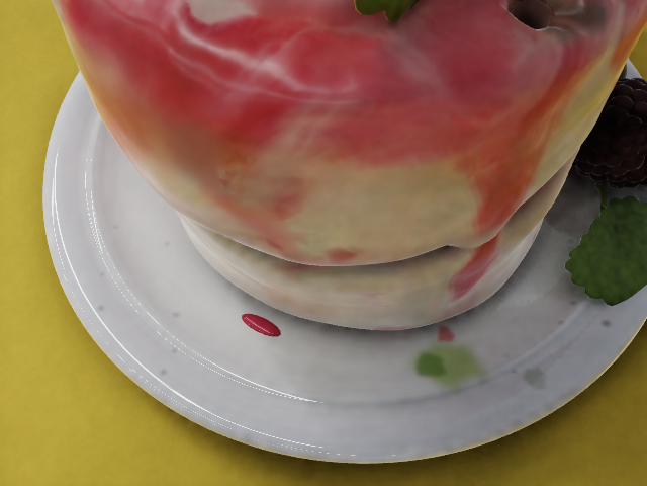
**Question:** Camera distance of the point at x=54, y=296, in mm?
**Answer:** About 120 millimetres

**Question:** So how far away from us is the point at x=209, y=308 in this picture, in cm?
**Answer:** About 10.9 centimetres

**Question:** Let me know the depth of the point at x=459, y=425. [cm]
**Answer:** About 9.5 centimetres

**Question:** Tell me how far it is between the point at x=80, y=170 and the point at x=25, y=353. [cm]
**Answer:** About 3.7 centimetres

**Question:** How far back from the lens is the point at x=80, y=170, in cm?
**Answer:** About 12.0 centimetres

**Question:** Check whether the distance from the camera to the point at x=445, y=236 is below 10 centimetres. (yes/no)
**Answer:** Yes

